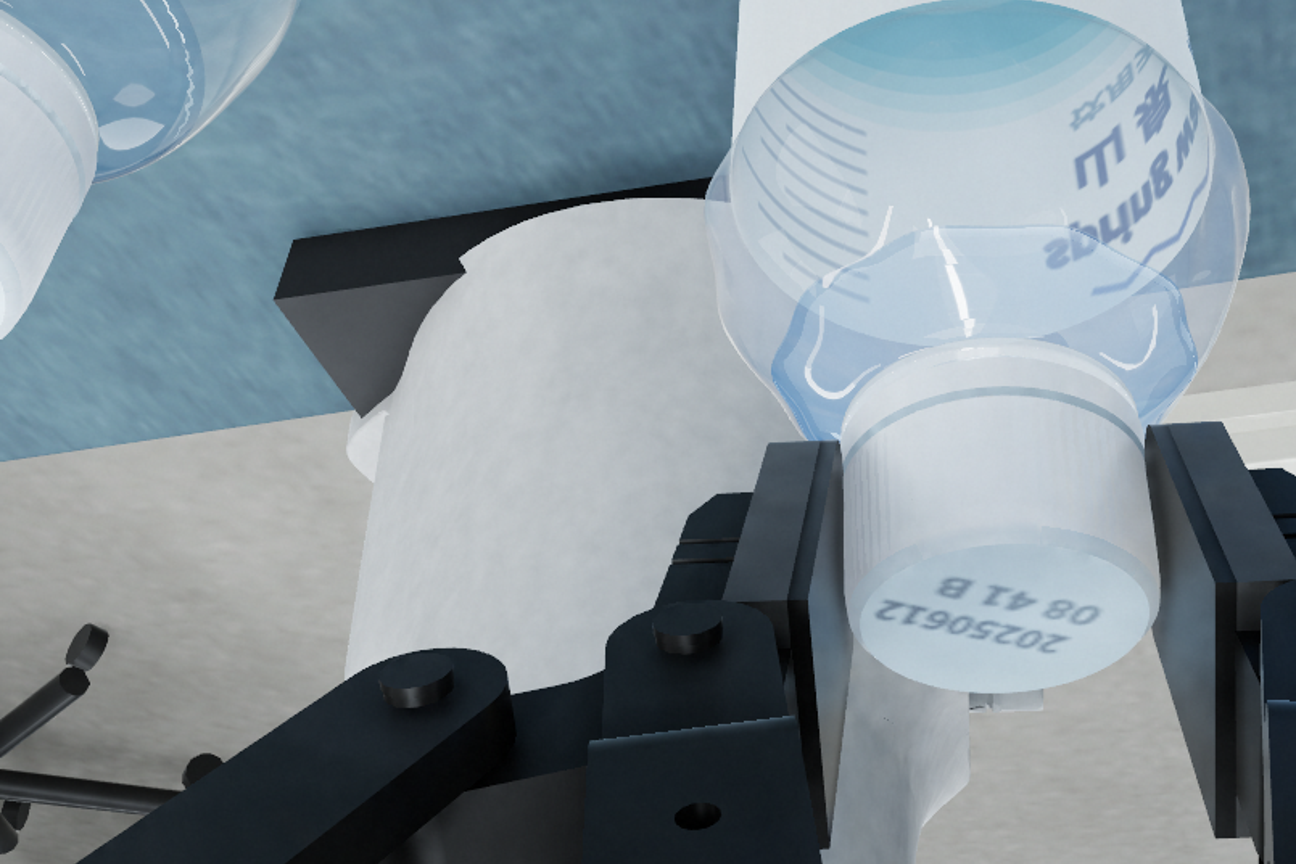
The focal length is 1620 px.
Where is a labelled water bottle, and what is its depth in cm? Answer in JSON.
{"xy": [1103, 198], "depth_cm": 15.5}
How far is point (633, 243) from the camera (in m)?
0.350
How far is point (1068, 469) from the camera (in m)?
0.145
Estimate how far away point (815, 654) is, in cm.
12.5
